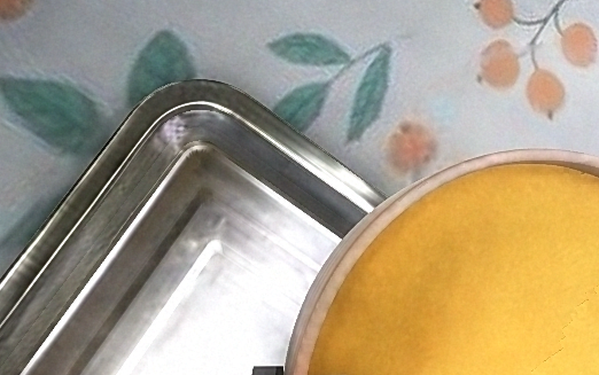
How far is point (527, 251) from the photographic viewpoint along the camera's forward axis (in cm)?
11.0

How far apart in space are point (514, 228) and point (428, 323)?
2.9 cm

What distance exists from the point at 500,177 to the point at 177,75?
131 mm

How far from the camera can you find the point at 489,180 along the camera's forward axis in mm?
105

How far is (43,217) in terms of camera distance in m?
0.169

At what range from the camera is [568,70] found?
227 mm

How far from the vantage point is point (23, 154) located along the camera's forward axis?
16.9 cm

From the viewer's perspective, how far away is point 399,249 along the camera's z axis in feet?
0.324

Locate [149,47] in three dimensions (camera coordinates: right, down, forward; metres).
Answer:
(-0.061, -0.057, 0.183)

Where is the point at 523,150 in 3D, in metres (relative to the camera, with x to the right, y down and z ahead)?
(0.048, -0.008, 0.103)

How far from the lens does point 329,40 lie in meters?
0.200

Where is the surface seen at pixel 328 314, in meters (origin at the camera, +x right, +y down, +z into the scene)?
(0.006, 0.026, 0.095)

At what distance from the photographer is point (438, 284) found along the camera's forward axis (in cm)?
10.4

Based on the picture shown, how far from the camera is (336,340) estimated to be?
95mm

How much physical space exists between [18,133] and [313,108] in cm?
11.7
